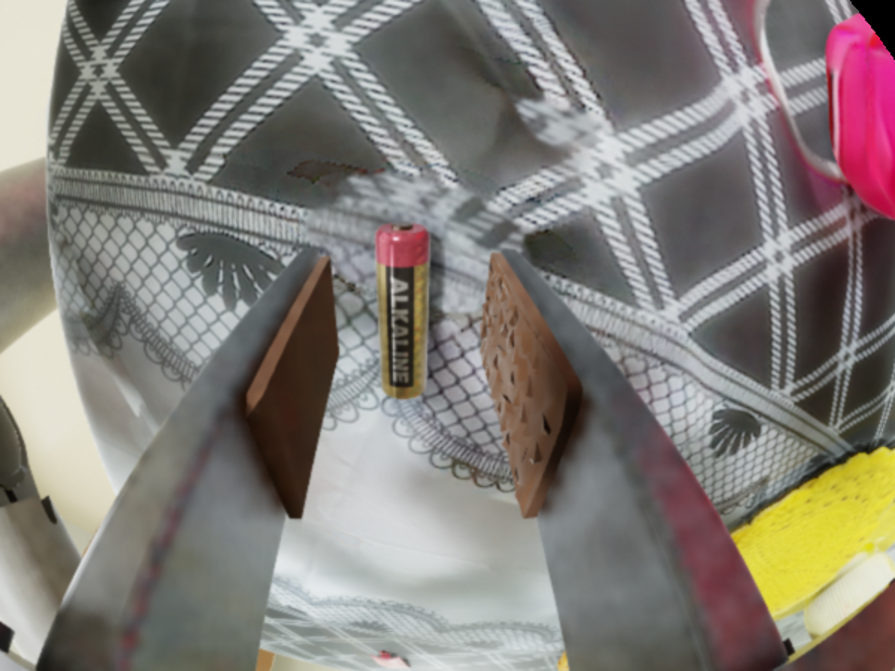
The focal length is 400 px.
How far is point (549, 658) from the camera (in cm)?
31.9
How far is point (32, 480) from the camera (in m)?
0.100
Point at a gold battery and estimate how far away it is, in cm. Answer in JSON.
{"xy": [402, 362], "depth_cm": 10.9}
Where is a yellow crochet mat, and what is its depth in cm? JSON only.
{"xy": [822, 544], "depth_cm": 17.2}
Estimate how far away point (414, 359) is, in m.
0.109
